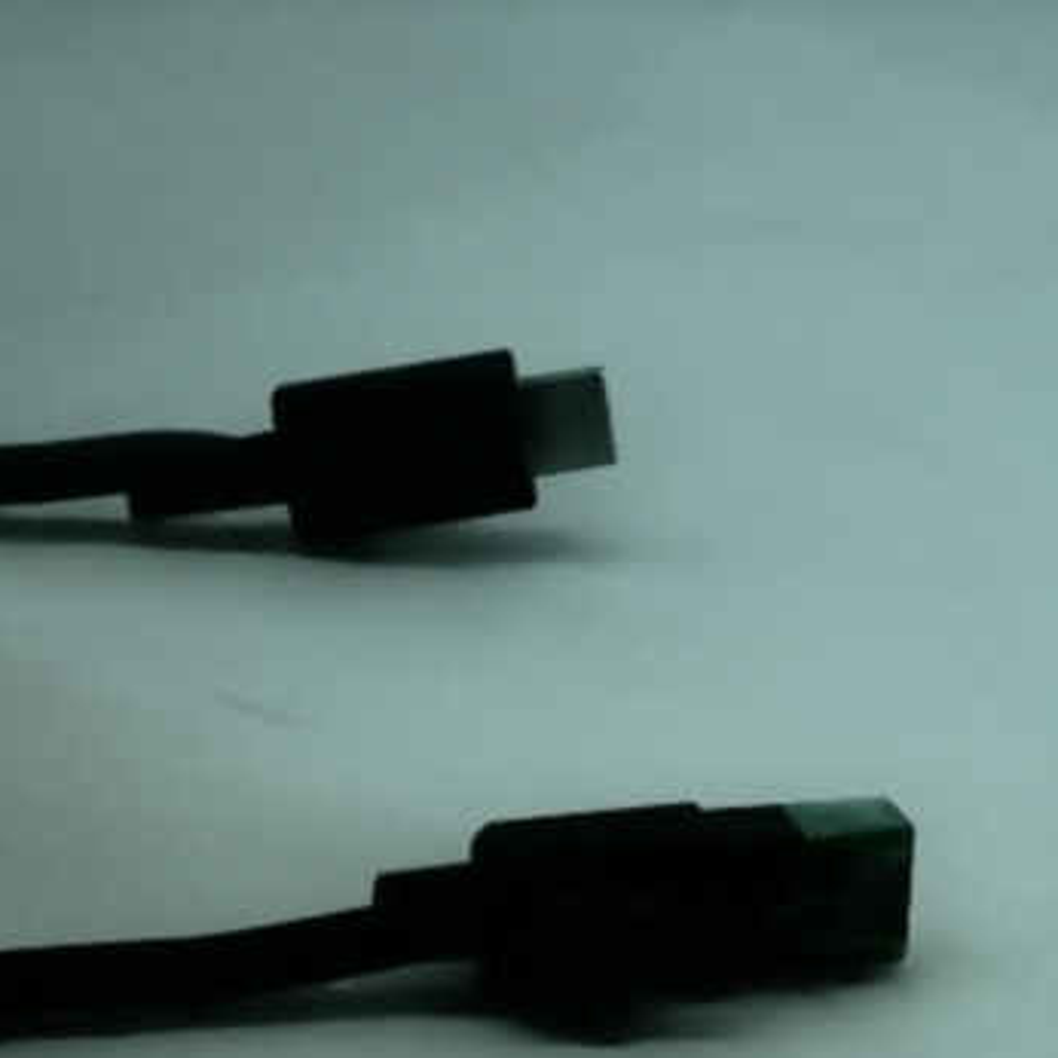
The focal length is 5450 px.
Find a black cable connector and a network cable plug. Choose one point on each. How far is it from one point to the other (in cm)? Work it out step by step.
Black cable connector: pixel (374, 429), depth ≈ 49.2 cm
Network cable plug: pixel (732, 915), depth ≈ 41.4 cm
Offset in the image plane ≈ 5.4 cm
Depth offset = 49.2 - 41.4 = 7.8 cm
Total distance = √(offset in the image plane² + depth offset²) = √(5.4² + 7.8²) = 9.5 cm
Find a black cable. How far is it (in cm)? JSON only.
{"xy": [273, 949], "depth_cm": 41.2}
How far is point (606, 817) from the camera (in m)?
0.421
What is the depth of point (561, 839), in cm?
41.6
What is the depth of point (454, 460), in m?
0.493
